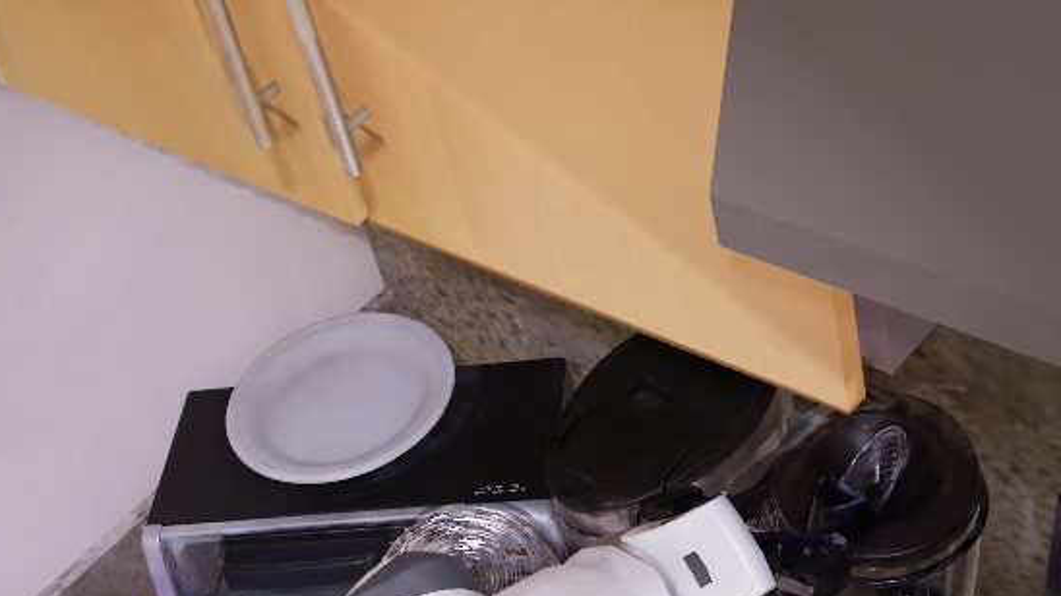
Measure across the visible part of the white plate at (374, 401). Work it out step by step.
Actual size ≈ 22.1 cm
Opposite edges: (227, 435), (452, 360)
Apparent size = √((452 − 227)² + (435 − 360)²) = 237 px
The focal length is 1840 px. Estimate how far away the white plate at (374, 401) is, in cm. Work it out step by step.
Distance = focal length × actual size / apparent size = 1840 × 22.1 / 237 = 171.6 cm
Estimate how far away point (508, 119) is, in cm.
110.5
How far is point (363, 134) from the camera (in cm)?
123.7
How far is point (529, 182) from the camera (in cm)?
113.5
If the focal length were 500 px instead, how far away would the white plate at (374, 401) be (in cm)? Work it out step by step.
Distance = focal length × actual size / apparent size = 500 × 22.1 / 237 = 46.6 cm
